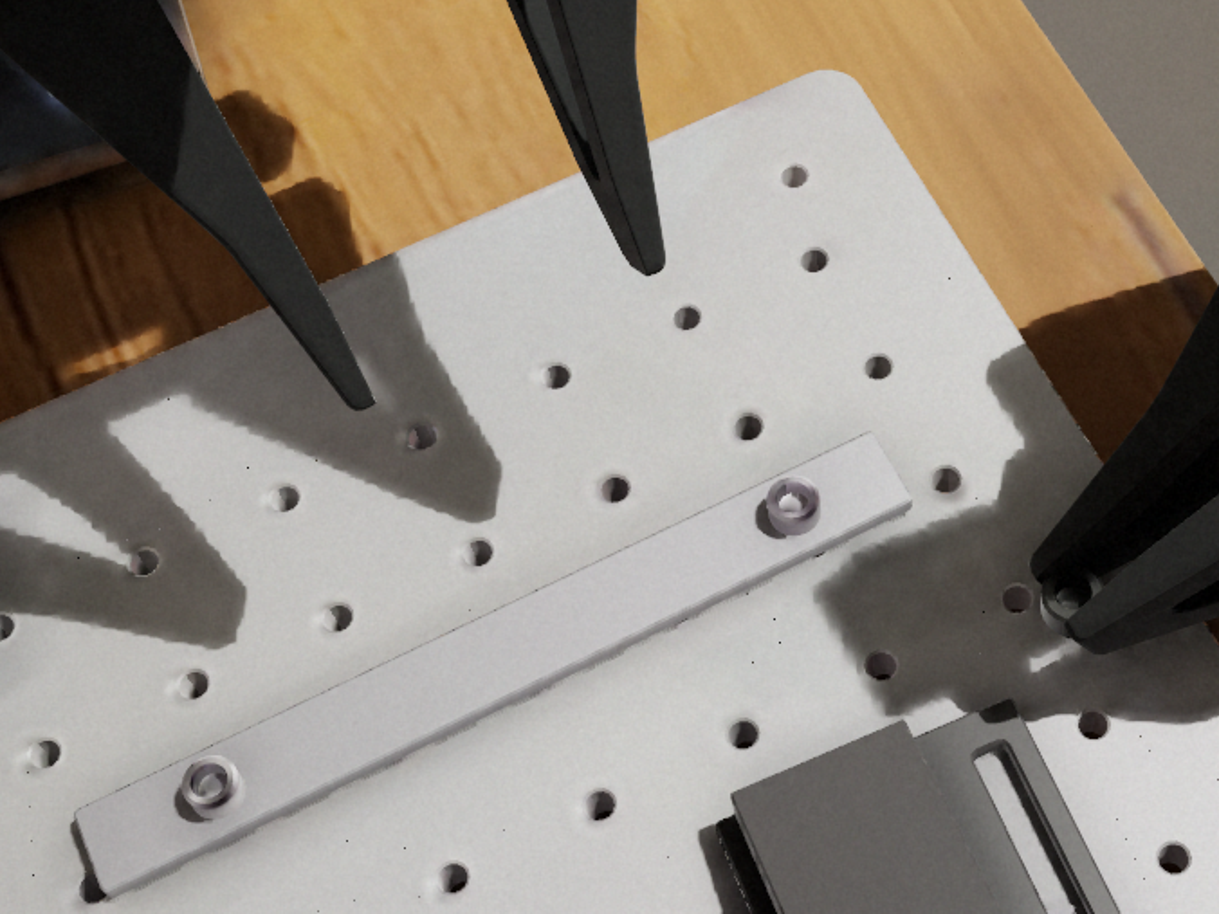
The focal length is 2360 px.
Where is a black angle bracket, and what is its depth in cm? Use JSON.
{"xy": [832, 831], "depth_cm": 35.5}
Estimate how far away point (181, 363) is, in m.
0.415
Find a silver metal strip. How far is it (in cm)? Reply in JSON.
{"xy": [372, 714], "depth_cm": 37.7}
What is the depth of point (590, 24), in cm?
31.6
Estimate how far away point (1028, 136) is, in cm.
45.2
